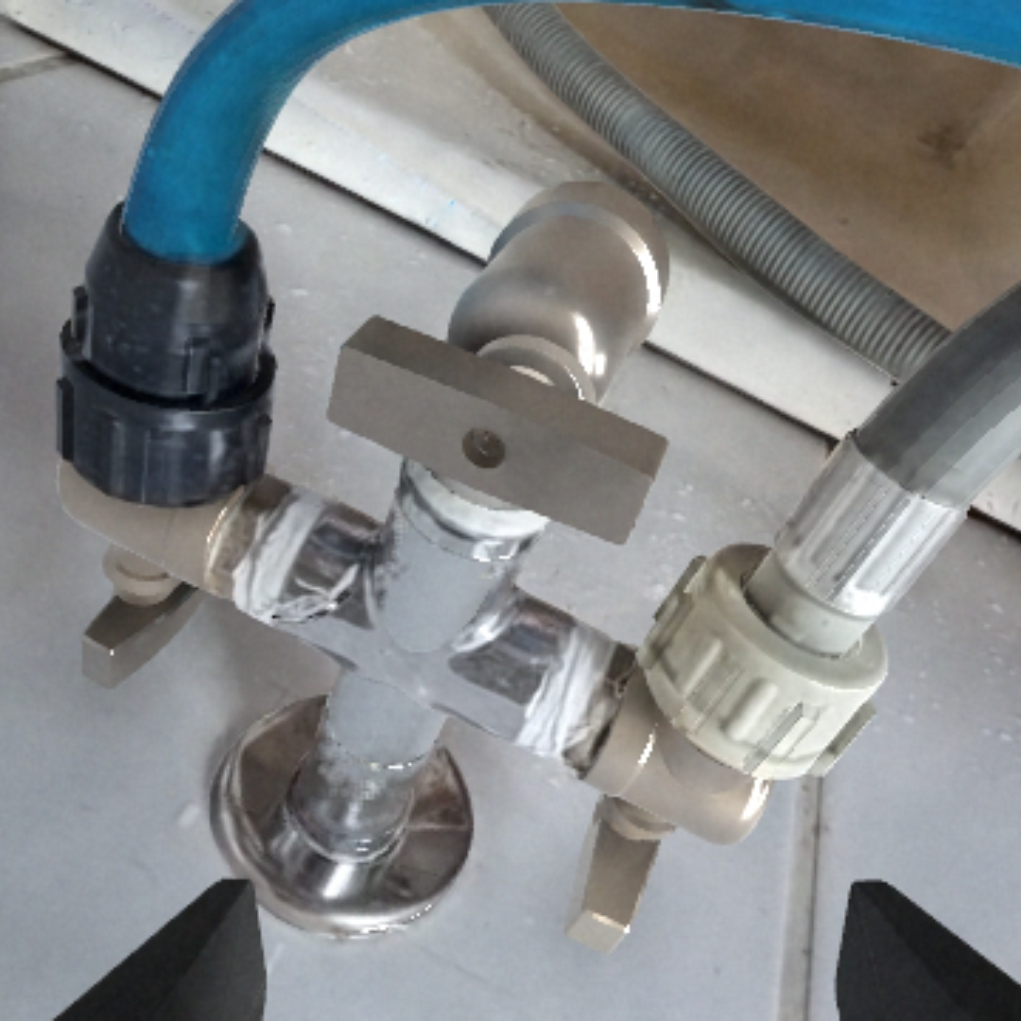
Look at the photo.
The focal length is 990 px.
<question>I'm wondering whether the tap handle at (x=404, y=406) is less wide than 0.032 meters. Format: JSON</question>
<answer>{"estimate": true}</answer>
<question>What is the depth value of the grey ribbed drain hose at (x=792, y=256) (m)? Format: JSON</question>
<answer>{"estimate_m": 0.387}</answer>
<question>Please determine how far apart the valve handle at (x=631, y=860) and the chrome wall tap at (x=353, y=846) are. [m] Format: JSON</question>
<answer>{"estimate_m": 0.056}</answer>
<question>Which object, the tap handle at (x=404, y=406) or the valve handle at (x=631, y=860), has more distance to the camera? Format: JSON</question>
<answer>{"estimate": "valve handle"}</answer>
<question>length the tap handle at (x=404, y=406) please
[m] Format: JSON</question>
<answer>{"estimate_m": 0.038}</answer>
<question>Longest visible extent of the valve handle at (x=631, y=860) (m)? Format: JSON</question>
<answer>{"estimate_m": 0.020}</answer>
